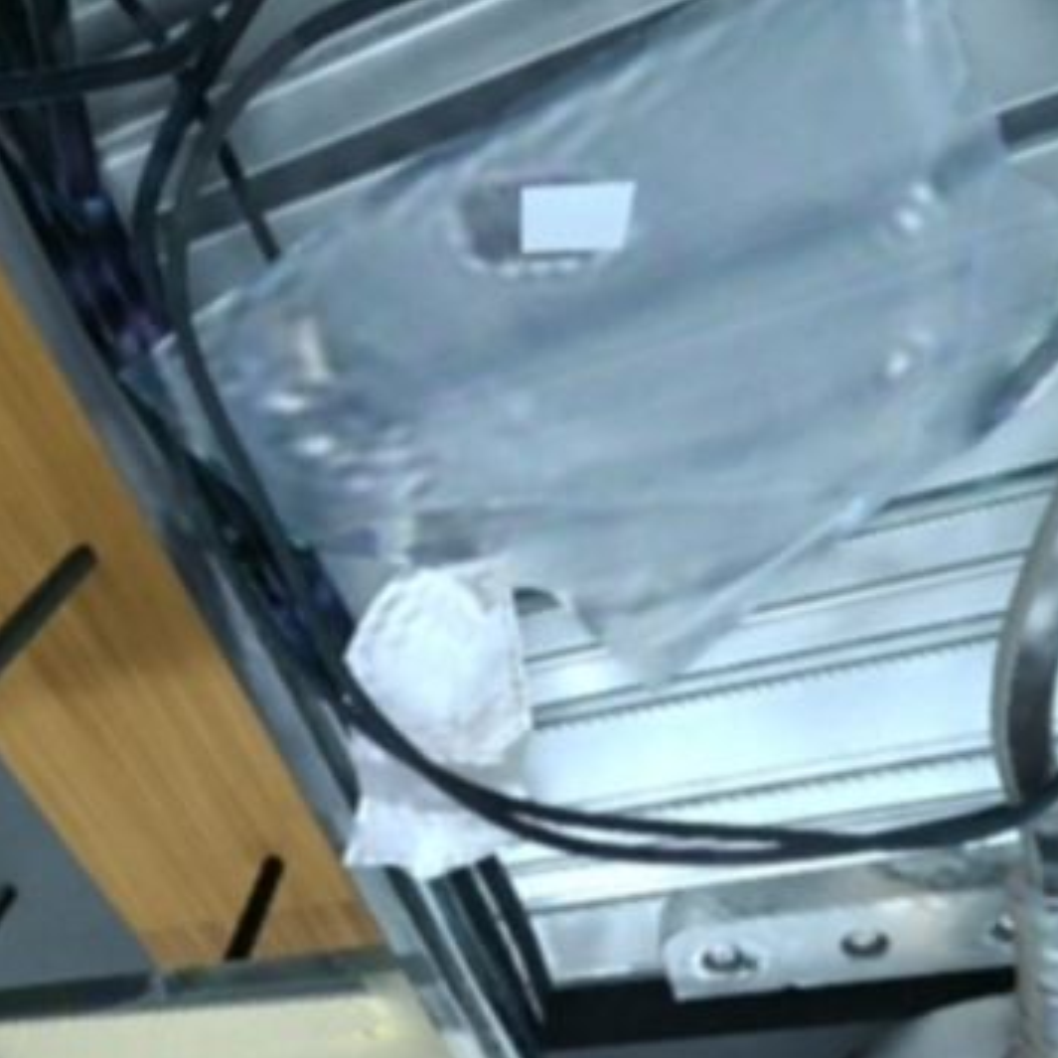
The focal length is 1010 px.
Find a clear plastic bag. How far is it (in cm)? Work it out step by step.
Pixel: (710, 207)
Opposite edges: (355, 556), (986, 82)
Size in the image = √((986 − 355)² + (556 − 82)²) = 789 px
Real size ≈ 16.9 cm
Distance from the camera = focal length × real size ÷ size in the image = 1010 × 16.9 ÷ 789 = 21.6 cm
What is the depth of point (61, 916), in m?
1.61
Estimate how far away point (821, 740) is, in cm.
30.0
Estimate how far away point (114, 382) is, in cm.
25.5
